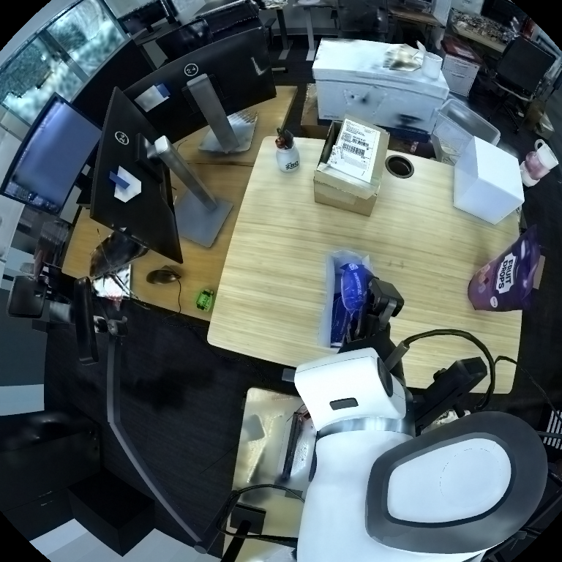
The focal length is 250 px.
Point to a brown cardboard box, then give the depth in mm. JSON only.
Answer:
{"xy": [366, 151], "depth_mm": 548}

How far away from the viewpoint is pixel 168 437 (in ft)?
4.67

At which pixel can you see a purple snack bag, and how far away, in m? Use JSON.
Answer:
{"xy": [514, 287], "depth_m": 0.379}

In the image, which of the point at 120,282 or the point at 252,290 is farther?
the point at 120,282

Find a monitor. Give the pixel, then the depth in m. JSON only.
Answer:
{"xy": [145, 159], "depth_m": 0.525}

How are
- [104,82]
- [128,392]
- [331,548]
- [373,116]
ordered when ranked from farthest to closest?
1. [128,392]
2. [104,82]
3. [373,116]
4. [331,548]

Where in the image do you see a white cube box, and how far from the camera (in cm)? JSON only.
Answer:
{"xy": [499, 184], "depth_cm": 42.7}

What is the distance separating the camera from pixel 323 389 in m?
0.17

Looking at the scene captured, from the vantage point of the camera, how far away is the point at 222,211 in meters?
0.85

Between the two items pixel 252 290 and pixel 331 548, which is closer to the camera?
pixel 331 548

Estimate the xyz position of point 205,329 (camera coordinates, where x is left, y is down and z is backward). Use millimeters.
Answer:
(483, 313, -1541)

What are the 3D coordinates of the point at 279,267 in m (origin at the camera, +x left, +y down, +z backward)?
(0.005, -0.035, -0.645)

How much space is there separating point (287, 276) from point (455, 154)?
1.10 meters

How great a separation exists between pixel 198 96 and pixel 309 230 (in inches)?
21.60

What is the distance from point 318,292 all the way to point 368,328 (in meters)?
0.36

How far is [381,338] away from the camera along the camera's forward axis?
0.23 metres

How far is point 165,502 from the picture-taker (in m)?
0.36

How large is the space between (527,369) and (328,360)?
2.06 m

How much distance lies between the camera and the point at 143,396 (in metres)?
1.51

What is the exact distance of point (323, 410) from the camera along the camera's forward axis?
0.572 ft

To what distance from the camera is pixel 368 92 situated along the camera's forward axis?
0.69 meters
